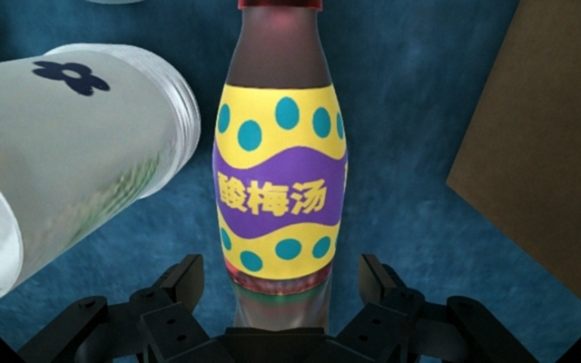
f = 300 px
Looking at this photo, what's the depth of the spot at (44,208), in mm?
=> About 75 mm.
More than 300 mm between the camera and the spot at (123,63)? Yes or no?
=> no
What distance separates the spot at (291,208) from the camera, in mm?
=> It's roughly 121 mm from the lens.
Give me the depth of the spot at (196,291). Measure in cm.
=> About 14.7 cm.
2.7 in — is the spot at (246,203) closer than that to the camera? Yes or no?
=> no
